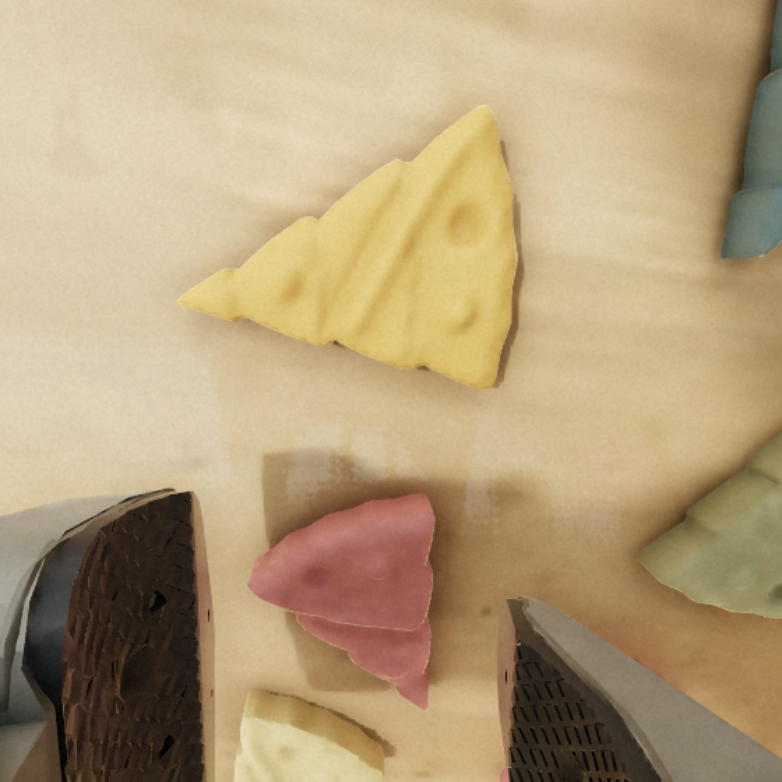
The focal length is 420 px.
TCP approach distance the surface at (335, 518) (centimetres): 0.7
